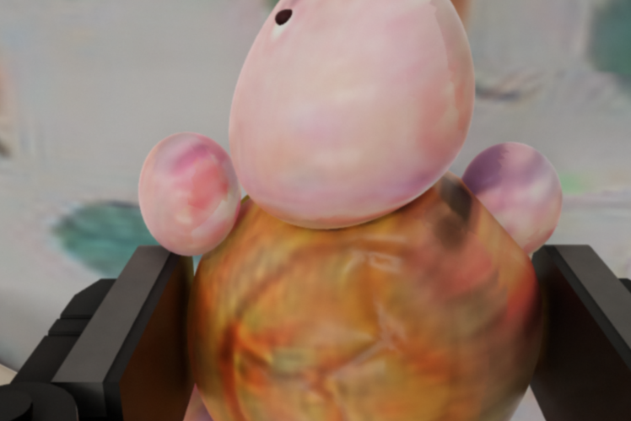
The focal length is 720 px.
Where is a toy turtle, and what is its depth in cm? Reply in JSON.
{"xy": [384, 336], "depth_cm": 8.3}
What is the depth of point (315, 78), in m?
0.073
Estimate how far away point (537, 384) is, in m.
0.103
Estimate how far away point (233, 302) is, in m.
0.091
